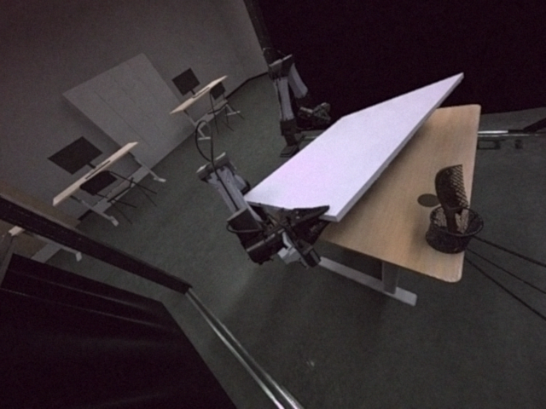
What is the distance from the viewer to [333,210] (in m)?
0.365

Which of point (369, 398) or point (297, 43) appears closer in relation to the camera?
point (369, 398)

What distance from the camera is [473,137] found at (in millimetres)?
654

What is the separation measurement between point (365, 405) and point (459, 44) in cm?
203.8

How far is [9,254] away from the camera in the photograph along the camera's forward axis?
68.4cm

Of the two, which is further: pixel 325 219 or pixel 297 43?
pixel 297 43

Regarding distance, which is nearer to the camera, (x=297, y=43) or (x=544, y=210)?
(x=544, y=210)

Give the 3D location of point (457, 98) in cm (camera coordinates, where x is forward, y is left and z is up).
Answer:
(129.8, -133.3, 76.6)

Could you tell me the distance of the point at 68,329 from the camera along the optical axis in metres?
0.706

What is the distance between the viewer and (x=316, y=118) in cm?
105.9

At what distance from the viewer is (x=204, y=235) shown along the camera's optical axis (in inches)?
74.91

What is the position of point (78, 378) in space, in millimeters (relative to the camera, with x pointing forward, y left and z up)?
(546, 592, -530)

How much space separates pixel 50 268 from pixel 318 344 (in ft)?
4.789

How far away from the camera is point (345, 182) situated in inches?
16.99

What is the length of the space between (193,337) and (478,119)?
1909mm

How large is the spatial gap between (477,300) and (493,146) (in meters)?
1.118

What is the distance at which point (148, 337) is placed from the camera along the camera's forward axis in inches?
36.78
